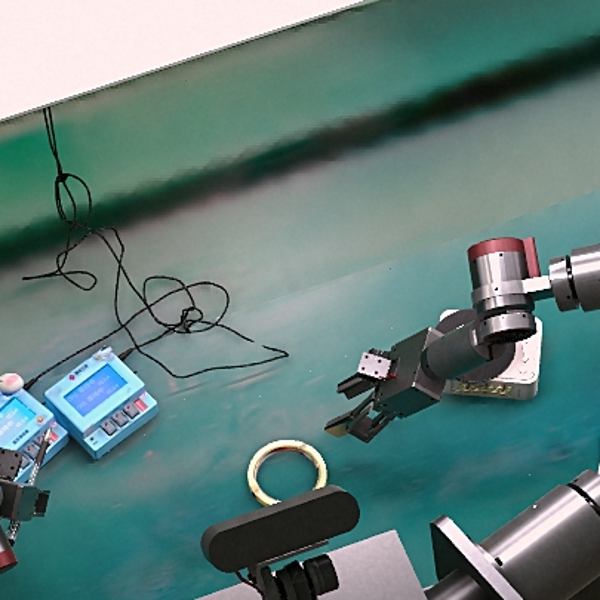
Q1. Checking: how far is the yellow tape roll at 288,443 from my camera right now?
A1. 14.2 feet

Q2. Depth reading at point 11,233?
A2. 14.9 feet

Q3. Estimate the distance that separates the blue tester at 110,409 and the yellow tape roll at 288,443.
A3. 0.7 feet

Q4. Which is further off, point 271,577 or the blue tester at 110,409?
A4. The blue tester at 110,409

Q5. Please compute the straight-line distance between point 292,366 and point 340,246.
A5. 0.6 feet

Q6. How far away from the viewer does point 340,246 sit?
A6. 14.8 feet

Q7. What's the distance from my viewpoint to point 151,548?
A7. 14.0 feet

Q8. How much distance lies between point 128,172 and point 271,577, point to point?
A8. 3.9 feet

